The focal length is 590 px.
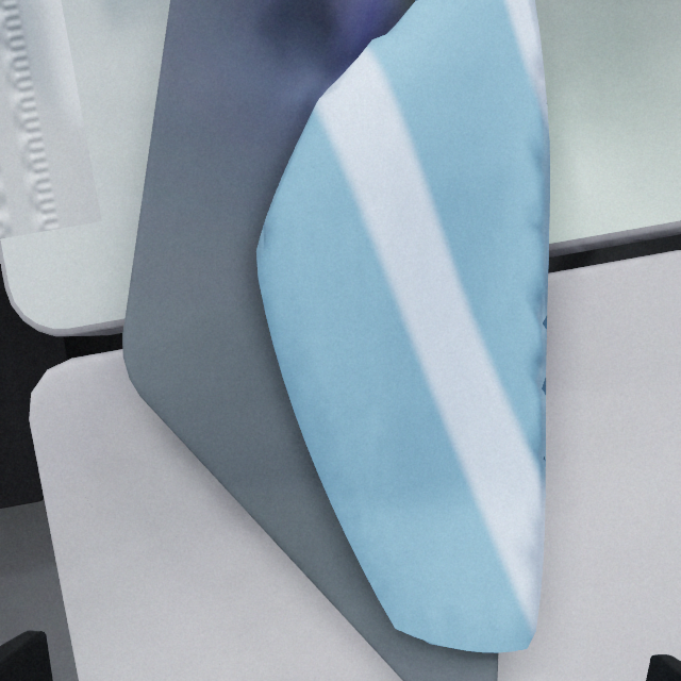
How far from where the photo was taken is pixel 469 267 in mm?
151

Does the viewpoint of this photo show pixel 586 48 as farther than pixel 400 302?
Yes

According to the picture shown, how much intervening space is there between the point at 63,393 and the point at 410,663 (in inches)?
5.07

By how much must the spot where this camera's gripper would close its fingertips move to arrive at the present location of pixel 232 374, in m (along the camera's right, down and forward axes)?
(-0.030, -0.047, 0.058)

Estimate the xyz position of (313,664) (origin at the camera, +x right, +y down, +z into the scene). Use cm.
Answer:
(-0.9, 10.2, 18.4)

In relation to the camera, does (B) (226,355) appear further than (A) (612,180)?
No

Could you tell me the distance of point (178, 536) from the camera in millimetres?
183

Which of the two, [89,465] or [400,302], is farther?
[89,465]

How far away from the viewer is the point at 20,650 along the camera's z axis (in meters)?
0.090

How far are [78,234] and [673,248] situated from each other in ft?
3.198

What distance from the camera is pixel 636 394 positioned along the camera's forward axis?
0.603 ft

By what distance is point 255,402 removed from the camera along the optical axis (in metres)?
0.157

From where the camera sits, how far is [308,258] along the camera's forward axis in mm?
144

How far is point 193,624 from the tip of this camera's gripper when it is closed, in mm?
103

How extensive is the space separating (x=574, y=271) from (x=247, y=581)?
0.463 feet

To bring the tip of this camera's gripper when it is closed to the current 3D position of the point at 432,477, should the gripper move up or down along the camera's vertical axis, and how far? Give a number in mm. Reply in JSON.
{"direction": "up", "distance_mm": 20}

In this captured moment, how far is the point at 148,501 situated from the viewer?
0.600ft

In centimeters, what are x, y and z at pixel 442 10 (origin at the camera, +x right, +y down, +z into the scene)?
(2.4, -8.0, 14.1)

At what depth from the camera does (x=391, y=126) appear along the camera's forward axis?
0.139 m

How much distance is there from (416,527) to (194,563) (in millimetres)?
76

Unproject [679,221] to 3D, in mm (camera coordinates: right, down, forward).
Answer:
(106, -37, 183)

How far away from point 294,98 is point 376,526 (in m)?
0.114

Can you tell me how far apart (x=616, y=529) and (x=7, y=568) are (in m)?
1.013

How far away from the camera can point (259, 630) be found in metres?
0.184

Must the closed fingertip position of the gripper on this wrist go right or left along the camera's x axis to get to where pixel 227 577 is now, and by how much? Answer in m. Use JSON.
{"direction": "left", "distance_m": 0.036}
